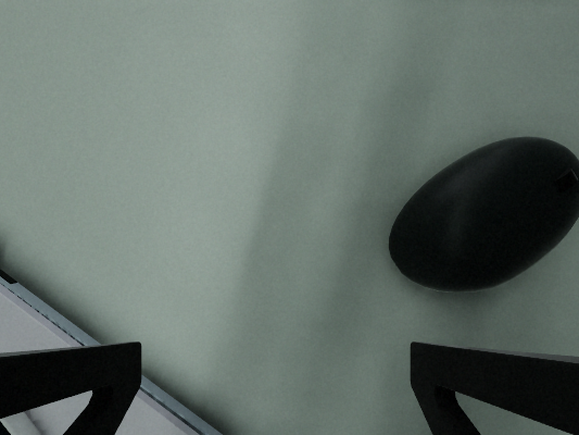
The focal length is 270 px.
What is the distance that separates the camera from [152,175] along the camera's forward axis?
15.2 cm

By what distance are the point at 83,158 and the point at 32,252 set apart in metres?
0.060

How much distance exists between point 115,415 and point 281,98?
0.489 ft

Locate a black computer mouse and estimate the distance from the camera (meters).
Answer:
[455, 226], 0.120 meters

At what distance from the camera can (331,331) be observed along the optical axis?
154 mm

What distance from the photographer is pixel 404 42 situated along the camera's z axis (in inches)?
5.97

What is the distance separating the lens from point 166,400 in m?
0.143

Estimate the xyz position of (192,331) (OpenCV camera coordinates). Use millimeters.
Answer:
(-54, 64, 153)

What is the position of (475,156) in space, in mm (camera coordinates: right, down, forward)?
(91, -30, 135)

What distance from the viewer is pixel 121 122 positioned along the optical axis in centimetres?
15.1

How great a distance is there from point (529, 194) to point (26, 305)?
0.243 m

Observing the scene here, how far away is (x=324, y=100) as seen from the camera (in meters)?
0.152

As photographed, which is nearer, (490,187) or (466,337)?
(490,187)

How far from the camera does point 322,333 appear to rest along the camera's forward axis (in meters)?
0.154

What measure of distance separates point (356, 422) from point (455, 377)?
11.7 centimetres

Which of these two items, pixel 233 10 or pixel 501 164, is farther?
pixel 233 10

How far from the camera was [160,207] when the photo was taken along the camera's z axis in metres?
0.152
